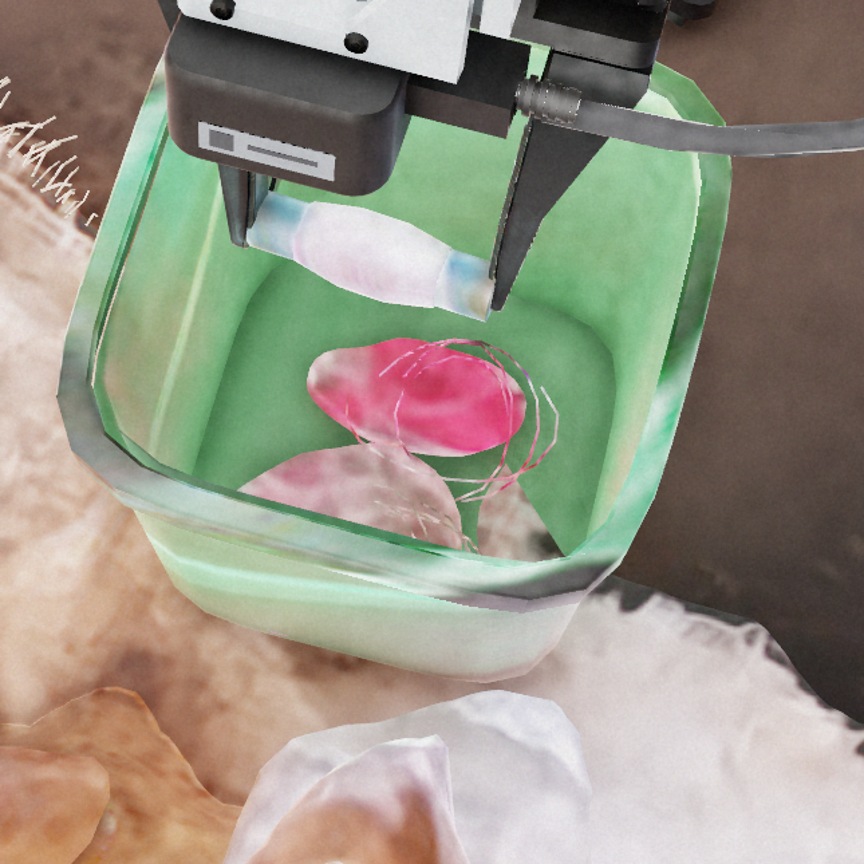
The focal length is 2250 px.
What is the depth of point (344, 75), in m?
0.393
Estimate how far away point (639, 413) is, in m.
0.648
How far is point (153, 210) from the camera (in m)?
0.604
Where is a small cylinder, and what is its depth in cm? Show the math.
Position in the image: (310, 233)
Edge pixels: (257, 216), (492, 294)
Size in pixels = sqrt((492 - 257)**2 + (294 - 216)**2) = 248 px
True size ~ 5.6 cm
Distance = focal length * true size / size in pixels = 2250 * 5.6 / 248 = 50.8 cm
